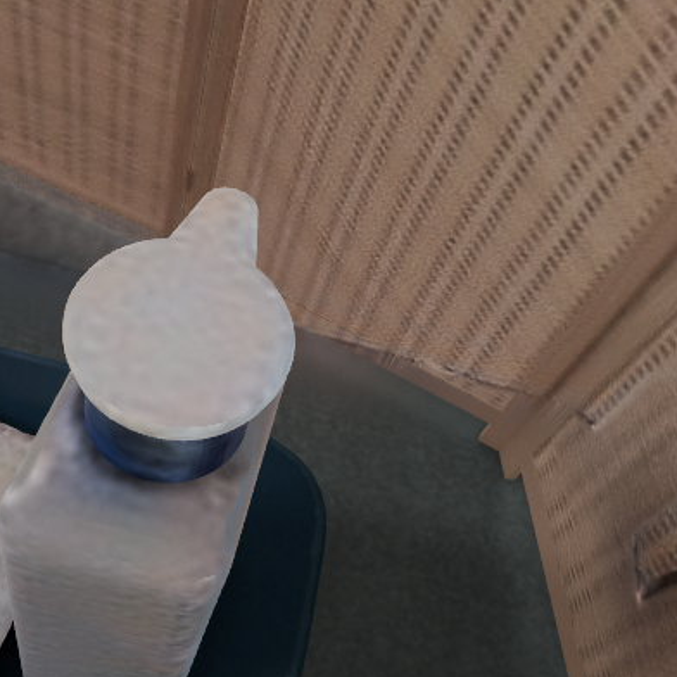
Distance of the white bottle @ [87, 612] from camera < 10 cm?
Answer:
No
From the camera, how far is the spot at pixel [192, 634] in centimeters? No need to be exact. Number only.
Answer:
20
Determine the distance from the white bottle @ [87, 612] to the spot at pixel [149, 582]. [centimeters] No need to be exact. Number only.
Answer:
3
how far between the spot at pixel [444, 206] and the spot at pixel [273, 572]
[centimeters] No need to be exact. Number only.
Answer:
71
